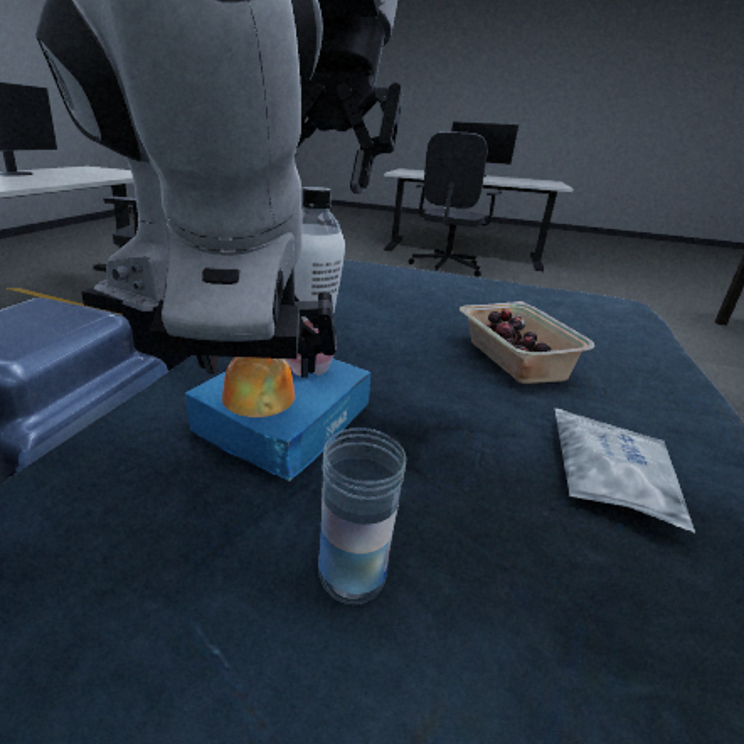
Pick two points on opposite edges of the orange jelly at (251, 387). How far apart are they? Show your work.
True size ≈ 7.0 cm
Edges: (222, 387), (292, 387)
Size in the image = 292 - 222 = 70 px
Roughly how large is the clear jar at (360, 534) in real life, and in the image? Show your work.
True size ≈ 12.2 cm
Edges: (358, 603), (365, 427)
Size in the image = √((365 - 358)² + (603 - 427)²) = 176 px
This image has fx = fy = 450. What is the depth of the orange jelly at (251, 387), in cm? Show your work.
Depth = focal length · true size / size in the image = 450 · 7.0 / 70 = 45.0 cm
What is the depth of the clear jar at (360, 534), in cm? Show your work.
Depth = focal length · true size / size in the image = 450 · 12.2 / 176 = 31.2 cm
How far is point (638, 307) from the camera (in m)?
0.974
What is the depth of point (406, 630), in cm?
31.1
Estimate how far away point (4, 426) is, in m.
0.558
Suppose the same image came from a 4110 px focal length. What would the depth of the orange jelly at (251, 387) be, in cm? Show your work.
Depth = focal length · true size / size in the image = 4110 · 7.0 / 70 = 411.0 cm
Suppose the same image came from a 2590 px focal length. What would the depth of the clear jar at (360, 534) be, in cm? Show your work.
Depth = focal length · true size / size in the image = 2590 · 12.2 / 176 = 179.5 cm
